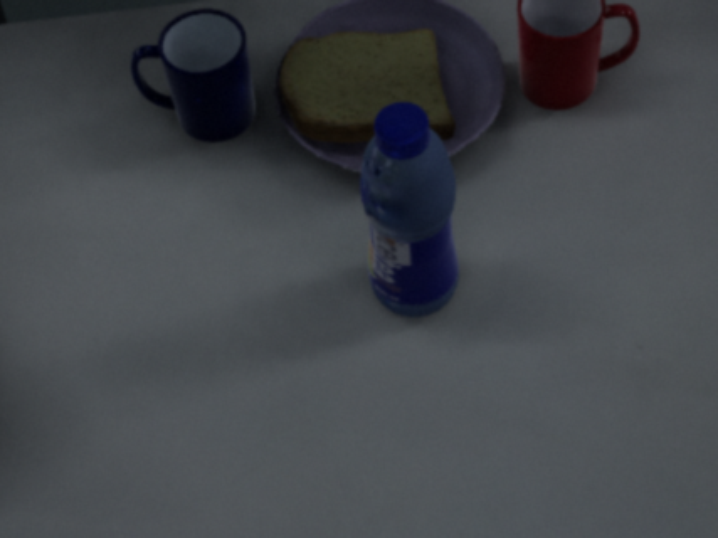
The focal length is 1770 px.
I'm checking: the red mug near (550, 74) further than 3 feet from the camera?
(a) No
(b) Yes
(b) Yes
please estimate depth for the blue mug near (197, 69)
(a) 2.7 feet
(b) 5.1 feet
(b) 5.1 feet
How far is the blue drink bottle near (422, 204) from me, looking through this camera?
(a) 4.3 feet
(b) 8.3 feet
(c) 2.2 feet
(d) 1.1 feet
(a) 4.3 feet
